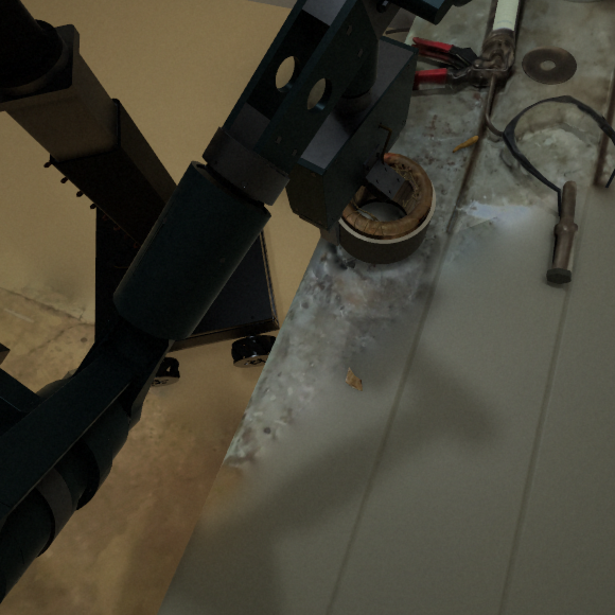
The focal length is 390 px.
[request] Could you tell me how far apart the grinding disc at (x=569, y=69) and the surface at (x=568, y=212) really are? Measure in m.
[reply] 0.311 m
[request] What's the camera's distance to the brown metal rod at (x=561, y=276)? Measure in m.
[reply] 0.526 m
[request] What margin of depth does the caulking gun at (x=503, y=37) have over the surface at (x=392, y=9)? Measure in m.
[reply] 0.434 m
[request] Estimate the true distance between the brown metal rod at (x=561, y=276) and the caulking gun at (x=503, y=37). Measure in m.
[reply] 0.420 m
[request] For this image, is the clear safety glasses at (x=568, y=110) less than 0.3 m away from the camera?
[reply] No
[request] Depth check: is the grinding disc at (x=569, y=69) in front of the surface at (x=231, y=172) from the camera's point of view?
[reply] No
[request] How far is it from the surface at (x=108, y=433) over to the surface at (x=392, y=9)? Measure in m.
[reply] 0.284 m
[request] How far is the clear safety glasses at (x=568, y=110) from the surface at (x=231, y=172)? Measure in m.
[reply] 0.672 m
